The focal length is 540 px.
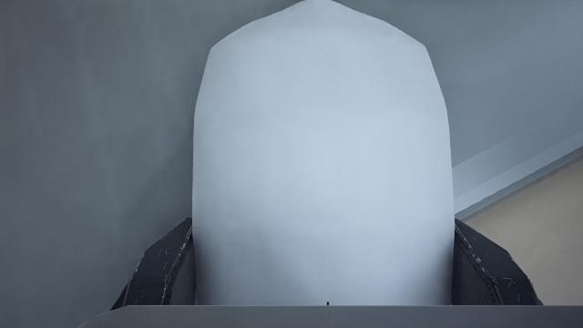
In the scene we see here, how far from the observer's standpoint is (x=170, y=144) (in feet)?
0.56

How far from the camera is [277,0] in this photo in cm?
17.8

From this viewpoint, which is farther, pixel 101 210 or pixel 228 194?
pixel 101 210

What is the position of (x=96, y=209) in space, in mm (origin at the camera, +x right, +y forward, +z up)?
(-61, 168, -14)

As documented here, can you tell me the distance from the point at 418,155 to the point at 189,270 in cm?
5.7

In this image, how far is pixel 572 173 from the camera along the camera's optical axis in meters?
0.19

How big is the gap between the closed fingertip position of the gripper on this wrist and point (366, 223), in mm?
21

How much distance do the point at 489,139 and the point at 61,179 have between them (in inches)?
5.39

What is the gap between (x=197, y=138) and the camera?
124 mm

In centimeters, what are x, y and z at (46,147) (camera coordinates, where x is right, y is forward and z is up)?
(-7.7, 17.0, 0.5)

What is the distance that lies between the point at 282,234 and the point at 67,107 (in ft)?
0.31

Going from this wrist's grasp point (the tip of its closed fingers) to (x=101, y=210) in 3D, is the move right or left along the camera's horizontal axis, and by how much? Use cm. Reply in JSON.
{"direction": "left", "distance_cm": 6.7}

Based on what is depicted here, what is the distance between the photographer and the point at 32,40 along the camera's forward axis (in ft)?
0.57

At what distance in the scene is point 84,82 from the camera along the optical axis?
173 millimetres

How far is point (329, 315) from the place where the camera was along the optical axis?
30 millimetres

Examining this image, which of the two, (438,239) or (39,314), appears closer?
(438,239)

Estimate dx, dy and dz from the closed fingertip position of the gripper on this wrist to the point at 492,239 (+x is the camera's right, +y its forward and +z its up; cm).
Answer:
(6.3, 5.5, -1.1)

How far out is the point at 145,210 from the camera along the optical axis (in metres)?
0.17

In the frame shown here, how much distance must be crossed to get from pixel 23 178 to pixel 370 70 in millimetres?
115

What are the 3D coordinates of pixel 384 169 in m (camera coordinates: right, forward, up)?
(0.020, 0.117, -0.001)

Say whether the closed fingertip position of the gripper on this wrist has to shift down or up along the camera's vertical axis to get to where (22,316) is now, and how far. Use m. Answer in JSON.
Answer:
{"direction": "down", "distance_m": 0.031}

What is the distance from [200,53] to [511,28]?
103 millimetres

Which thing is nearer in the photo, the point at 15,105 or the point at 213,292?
the point at 213,292

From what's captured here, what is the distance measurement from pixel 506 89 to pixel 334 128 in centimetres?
8.7

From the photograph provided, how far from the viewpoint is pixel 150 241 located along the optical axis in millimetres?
167
